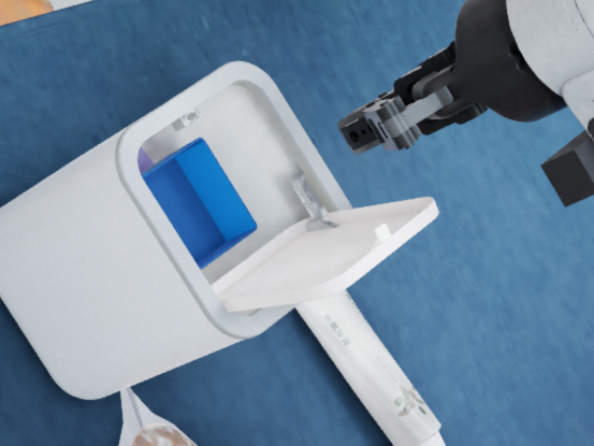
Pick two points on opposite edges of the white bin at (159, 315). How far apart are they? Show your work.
True size: about 20.8 cm
Edges: (28, 339), (319, 154)
Size in the image = sqrt((319 - 28)^2 + (339 - 154)^2) = 345 px
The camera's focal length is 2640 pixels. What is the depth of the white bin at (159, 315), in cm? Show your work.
Distance = focal length * true size / size in the image = 2640 * 20.8 / 345 = 159.2 cm
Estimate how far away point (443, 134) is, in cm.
190.0
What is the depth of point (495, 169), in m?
1.92
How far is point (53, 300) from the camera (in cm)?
156.6
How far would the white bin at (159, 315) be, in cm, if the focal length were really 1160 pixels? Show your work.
Distance = focal length * true size / size in the image = 1160 * 20.8 / 345 = 69.9 cm
